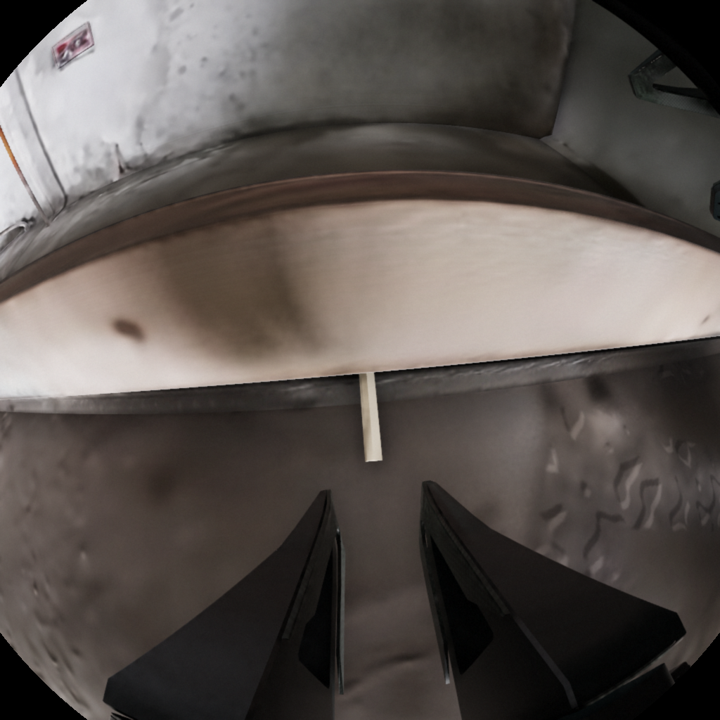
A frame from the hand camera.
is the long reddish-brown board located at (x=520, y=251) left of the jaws No
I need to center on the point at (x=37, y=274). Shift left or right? left
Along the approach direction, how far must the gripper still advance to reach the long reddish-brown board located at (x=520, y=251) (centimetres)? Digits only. 3.3
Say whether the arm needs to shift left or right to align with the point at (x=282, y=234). left
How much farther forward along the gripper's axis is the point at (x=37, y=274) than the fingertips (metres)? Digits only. 0.032
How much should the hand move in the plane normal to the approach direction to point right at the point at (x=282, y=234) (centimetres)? left by 2.8 and up by 7.9
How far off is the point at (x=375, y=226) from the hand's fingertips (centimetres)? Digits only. 8.5
